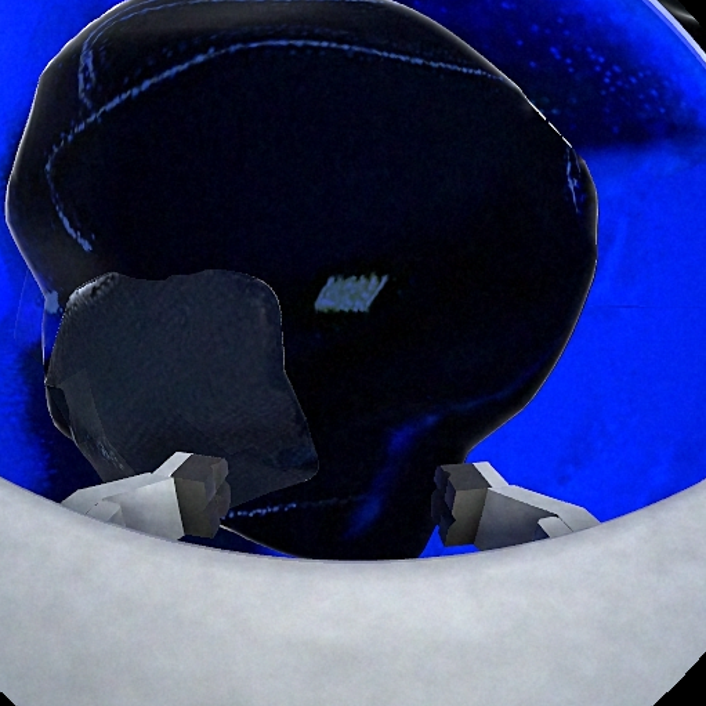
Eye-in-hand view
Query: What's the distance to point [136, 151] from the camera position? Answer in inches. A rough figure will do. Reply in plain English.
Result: Estimated at 3 inches.
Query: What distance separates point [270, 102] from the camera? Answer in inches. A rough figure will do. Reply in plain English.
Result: Looks like 3 inches.
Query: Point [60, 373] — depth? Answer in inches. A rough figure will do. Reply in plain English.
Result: Close to 6 inches.
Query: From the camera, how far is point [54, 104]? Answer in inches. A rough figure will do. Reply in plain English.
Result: Its depth is about 3 inches.
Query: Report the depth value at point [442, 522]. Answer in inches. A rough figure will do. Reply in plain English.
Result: The camera is 3 inches from point [442, 522].
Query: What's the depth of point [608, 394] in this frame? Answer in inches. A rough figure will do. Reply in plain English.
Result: Somewhere near 6 inches.
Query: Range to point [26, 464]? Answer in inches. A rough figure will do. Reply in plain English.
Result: It's 6 inches away.
